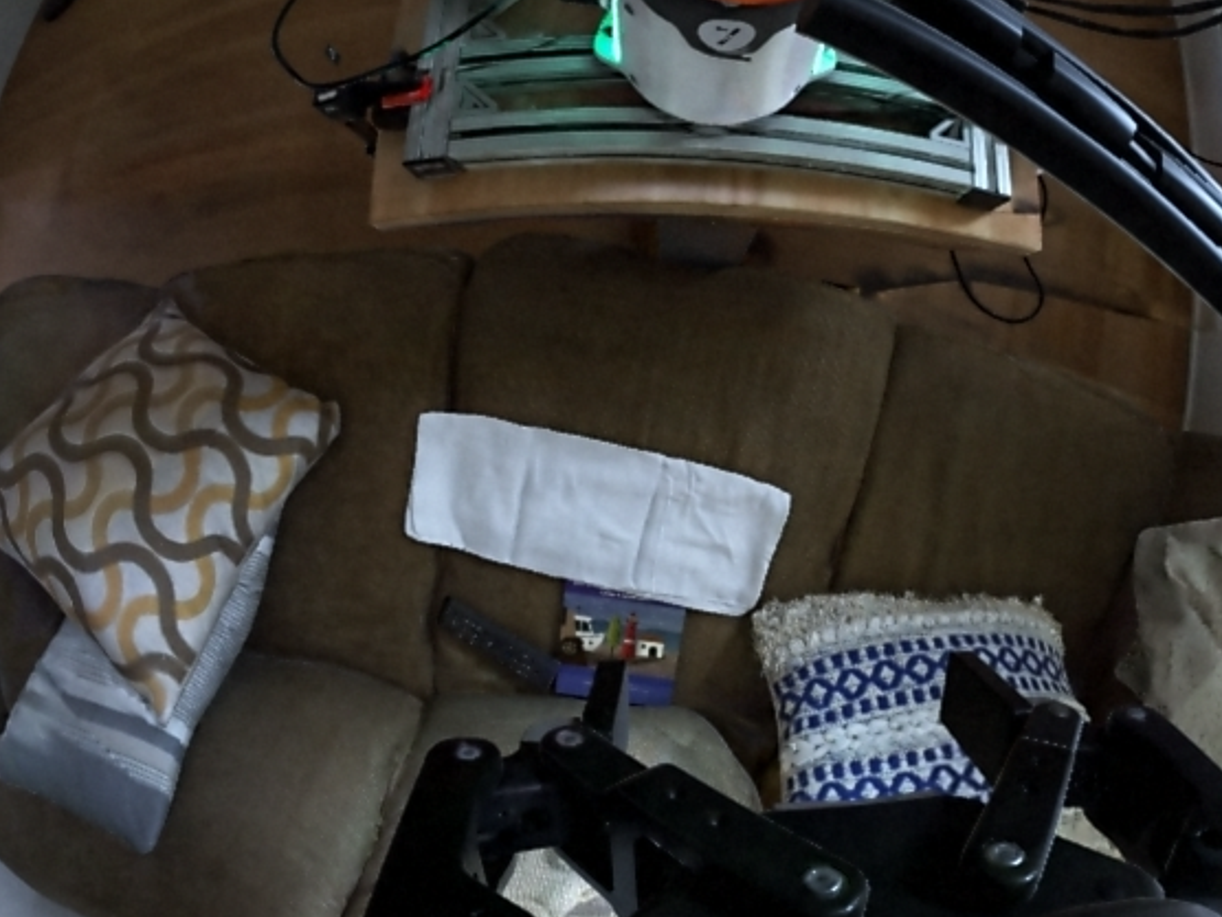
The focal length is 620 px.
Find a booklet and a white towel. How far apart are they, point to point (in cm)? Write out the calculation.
Booklet: pixel (627, 630), depth ≈ 79.0 cm
White towel: pixel (587, 482), depth ≈ 74.0 cm
Offset in the image plane ≈ 19.0 cm
Depth offset = 79.0 - 74.0 = 5.0 cm
Straight-line distance = sqrt(offset in the image plane^2 + depth offset^2) = sqrt(19.0^2 + 5.0^2) = 19.6 cm
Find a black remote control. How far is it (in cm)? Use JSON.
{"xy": [469, 630], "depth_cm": 78.2}
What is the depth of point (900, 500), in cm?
76.4
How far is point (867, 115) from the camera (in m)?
0.431
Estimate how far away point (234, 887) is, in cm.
49.3
